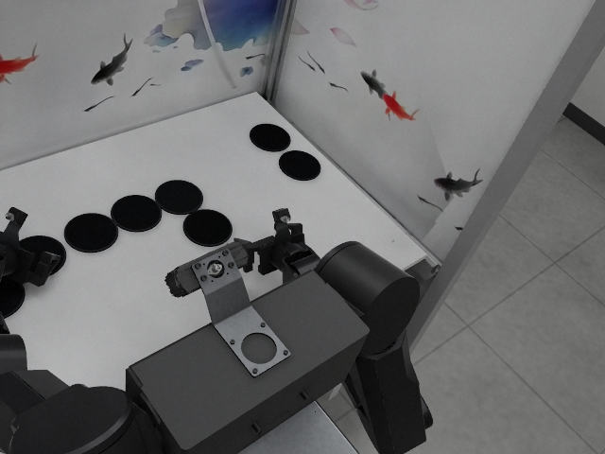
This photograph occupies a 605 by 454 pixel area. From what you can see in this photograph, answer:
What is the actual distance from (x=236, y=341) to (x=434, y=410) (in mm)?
1585

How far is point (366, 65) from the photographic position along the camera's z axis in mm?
1583

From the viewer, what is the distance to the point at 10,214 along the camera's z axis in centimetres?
119.5

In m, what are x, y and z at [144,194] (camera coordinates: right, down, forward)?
(-0.371, -0.076, 1.507)

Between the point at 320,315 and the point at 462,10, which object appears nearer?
the point at 320,315

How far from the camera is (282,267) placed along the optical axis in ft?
4.088

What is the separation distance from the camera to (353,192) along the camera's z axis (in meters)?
1.660

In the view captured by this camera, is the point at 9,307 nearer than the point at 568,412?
Yes

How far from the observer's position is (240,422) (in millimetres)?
673

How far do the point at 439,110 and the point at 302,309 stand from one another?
848 millimetres

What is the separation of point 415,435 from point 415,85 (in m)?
0.791

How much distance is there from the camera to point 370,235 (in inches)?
61.74

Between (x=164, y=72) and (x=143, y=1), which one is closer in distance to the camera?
(x=143, y=1)

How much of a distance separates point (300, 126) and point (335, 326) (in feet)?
3.900

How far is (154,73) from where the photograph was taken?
158.8 cm

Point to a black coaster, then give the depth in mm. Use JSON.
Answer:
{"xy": [200, 222], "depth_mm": 1478}

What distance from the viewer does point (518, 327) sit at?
8.034 ft

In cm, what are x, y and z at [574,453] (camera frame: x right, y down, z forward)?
(90.2, 75.1, 213.4)
